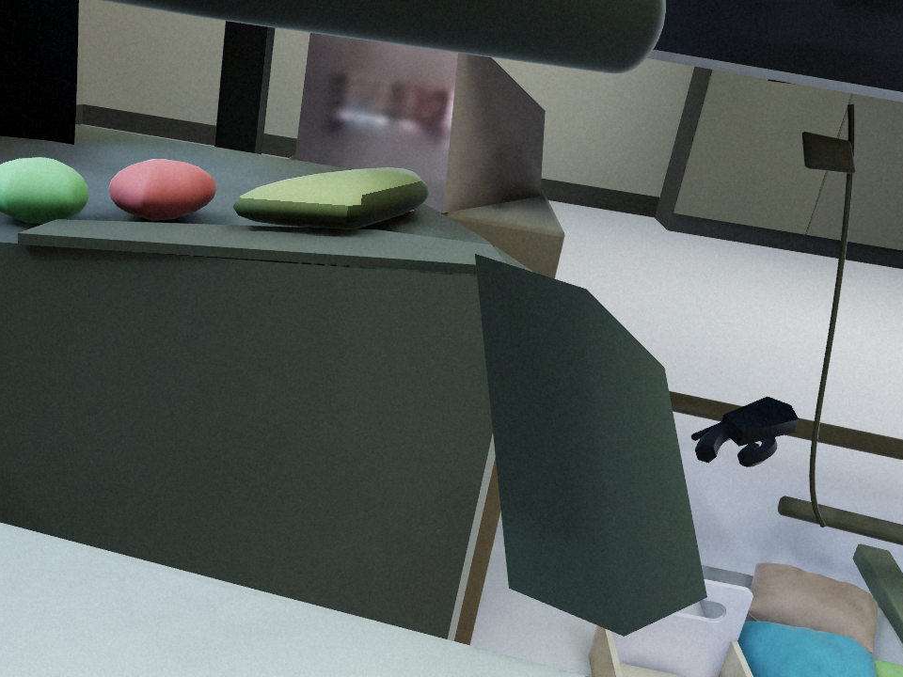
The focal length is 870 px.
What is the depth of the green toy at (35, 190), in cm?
39.4
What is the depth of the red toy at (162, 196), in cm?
43.5
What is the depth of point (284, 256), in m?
0.398
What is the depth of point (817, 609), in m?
1.106
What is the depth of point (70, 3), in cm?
57.3
